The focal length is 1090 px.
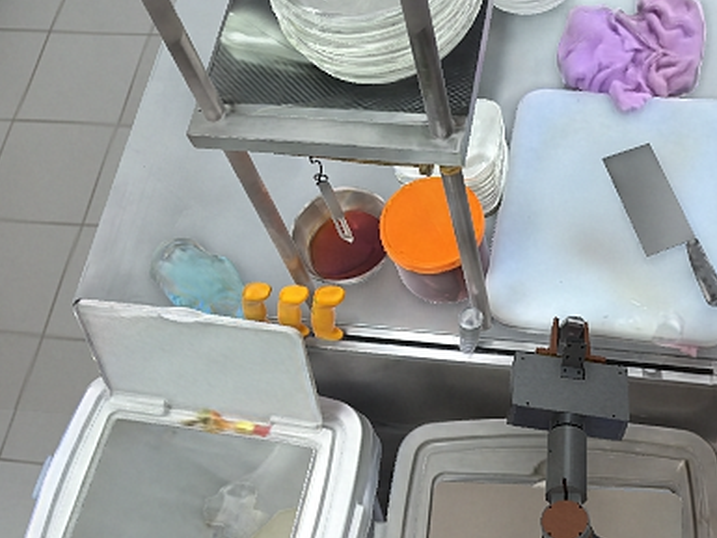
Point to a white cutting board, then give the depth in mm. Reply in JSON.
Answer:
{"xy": [544, 241], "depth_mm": 1577}

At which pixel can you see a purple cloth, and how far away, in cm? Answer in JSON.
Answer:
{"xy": [654, 41], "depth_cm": 168.4}

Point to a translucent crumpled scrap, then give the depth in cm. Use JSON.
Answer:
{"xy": [237, 525], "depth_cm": 198.1}

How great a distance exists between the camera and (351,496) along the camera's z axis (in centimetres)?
166.5

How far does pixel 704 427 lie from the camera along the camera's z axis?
1.618 m

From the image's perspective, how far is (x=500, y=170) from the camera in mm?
1596

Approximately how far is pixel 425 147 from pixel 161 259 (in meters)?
0.650

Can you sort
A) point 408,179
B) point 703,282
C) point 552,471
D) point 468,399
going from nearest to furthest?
1. point 552,471
2. point 703,282
3. point 408,179
4. point 468,399

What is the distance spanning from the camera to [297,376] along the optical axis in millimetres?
1639

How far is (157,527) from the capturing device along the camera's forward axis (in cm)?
193.1

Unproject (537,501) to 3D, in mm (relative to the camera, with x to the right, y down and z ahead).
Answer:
(259, 337, 1584)

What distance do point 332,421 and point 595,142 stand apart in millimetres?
594

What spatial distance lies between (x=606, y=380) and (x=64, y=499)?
0.888 meters

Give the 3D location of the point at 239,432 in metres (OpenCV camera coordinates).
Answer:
(-0.185, 0.256, 1.755)

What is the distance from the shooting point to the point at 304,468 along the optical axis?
192.9 centimetres

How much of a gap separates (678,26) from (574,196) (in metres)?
0.349

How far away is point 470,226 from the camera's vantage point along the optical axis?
130.9 cm

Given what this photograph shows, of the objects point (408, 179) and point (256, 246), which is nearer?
point (408, 179)

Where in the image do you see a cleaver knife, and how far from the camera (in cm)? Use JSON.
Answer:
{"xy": [654, 216], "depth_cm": 154.7}

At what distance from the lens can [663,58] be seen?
167.1 centimetres
